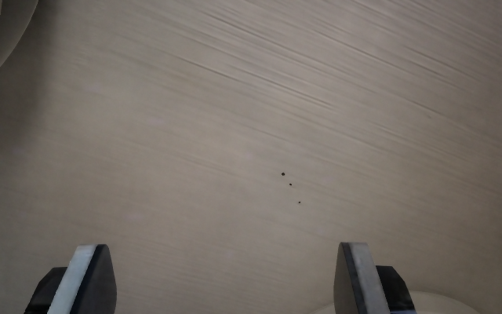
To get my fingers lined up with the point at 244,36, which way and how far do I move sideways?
right by 3 mm
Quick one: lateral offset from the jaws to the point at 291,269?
right by 36 mm
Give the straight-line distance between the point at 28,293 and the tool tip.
289 mm
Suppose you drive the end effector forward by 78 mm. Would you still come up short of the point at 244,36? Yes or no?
yes
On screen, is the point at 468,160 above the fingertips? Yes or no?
yes
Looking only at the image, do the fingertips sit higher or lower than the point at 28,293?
higher
